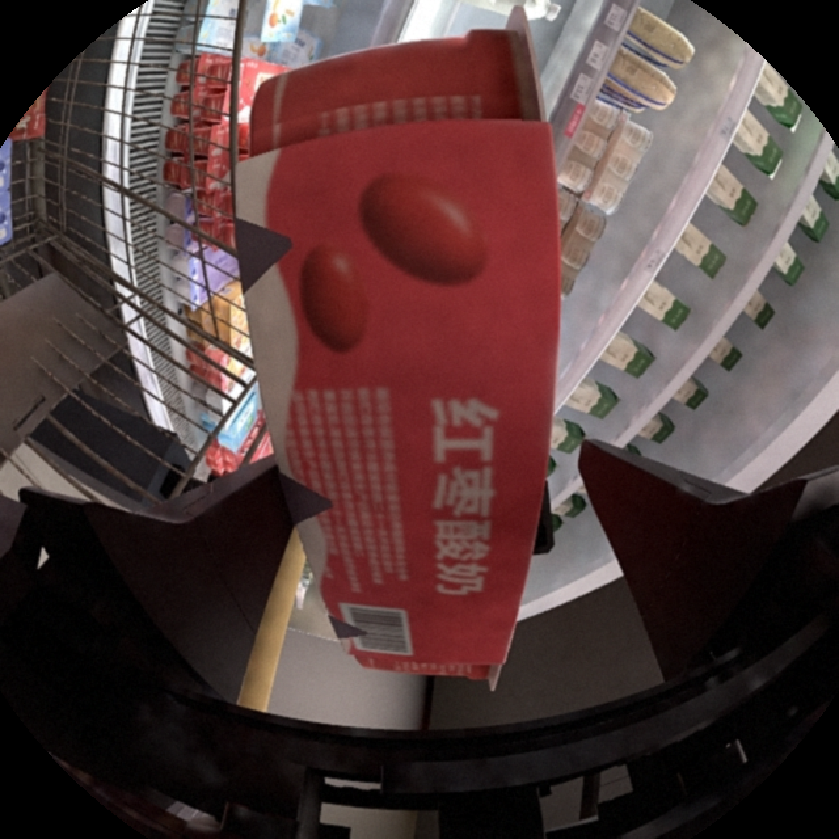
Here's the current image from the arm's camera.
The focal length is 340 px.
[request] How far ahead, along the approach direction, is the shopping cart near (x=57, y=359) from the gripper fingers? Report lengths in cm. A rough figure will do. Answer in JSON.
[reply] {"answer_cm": 10}
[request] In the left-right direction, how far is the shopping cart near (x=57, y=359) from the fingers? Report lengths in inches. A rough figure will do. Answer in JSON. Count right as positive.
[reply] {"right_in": -13}
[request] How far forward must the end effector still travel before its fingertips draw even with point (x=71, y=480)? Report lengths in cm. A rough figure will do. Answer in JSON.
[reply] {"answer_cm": 4}
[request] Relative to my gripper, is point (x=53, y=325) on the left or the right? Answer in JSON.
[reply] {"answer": "left"}
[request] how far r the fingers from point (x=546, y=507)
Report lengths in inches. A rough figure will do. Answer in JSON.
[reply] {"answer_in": 7}
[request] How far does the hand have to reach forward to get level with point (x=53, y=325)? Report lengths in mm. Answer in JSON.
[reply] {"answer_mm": 113}
